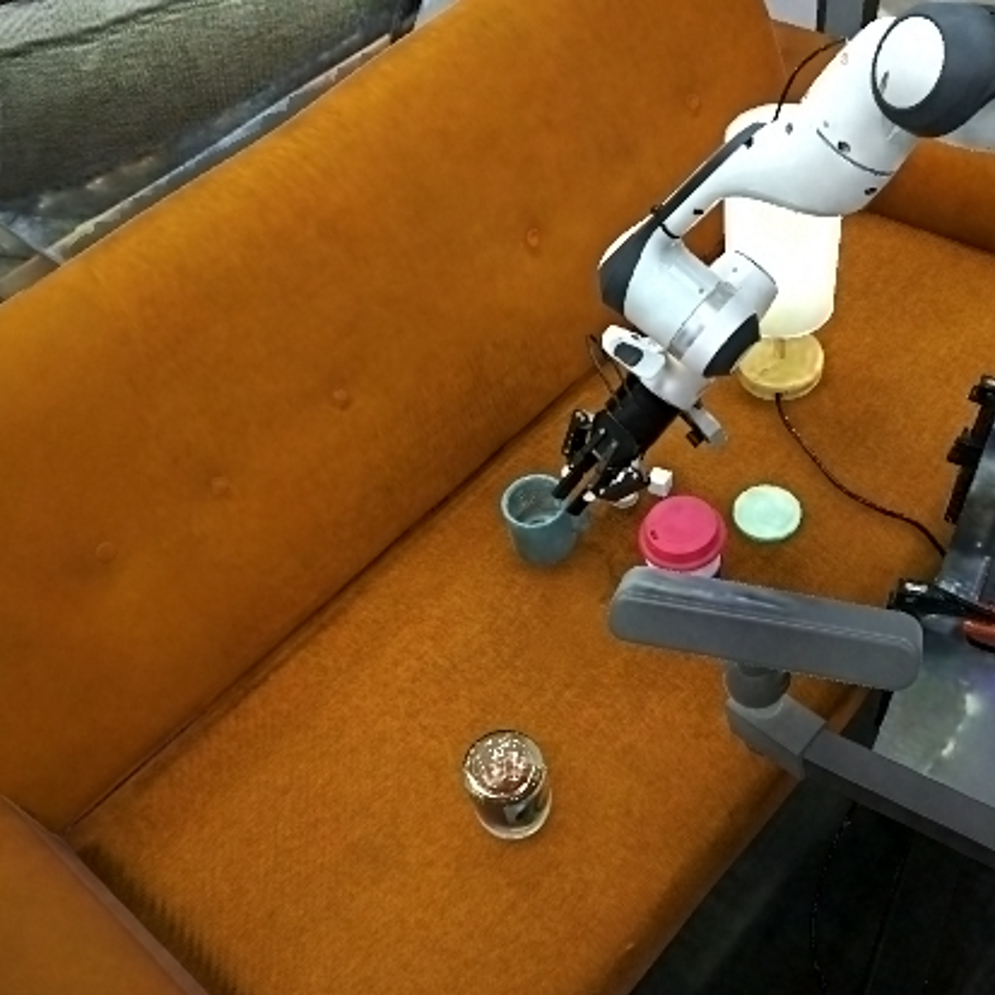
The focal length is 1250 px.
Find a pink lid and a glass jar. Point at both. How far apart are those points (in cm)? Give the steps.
Pink lid: pixel (692, 528), depth ~ 135.6 cm
Glass jar: pixel (497, 774), depth ~ 128.5 cm
Difference across the image ~ 32.6 cm
Depth difference = 135.6 - 128.5 = 7.1 cm
Distance = sqrt(difference across the image**2 + depth difference**2) = sqrt(32.6**2 + 7.1**2) = 33.4 cm
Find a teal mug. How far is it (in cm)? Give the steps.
Location: (533, 516)
Edges: (507, 489), (572, 549)
Size in pixels = sqrt((572 - 507)**2 + (549 - 489)**2) = 88 px
True size ~ 11.2 cm
Depth = focal length * true size / size in pixels = 1250 * 11.2 / 88 = 159.1 cm
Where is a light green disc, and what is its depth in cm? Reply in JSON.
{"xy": [750, 516], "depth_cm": 156.9}
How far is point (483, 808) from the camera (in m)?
1.286
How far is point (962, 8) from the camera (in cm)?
96.2
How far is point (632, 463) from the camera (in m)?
1.443
